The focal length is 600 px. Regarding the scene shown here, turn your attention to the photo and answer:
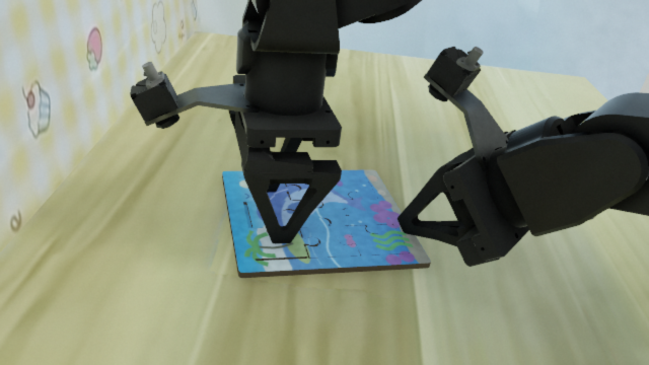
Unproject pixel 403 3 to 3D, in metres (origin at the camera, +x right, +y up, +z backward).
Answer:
(0.052, 0.118, -0.393)

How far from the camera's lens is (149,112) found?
16.04 inches

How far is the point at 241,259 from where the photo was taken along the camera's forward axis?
43.3 cm

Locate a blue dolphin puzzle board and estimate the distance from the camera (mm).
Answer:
(241, 252), 439 mm

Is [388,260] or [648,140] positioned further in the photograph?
[388,260]

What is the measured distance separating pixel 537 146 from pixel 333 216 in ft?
0.623

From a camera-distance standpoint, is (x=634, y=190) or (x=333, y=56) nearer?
(x=634, y=190)

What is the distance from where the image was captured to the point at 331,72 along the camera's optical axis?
0.426 metres

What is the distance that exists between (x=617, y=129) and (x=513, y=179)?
0.066 meters

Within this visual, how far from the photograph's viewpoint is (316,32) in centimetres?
38.1

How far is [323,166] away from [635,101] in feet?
0.651

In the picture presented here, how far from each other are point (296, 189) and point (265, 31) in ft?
0.607

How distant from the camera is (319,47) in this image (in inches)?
15.23

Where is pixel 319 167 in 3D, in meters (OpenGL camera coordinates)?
(-0.003, 0.010, -0.415)

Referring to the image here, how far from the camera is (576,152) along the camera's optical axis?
34.5 centimetres

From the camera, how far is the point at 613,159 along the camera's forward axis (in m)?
0.334

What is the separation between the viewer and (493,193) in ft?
1.304

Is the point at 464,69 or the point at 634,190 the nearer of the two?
the point at 634,190
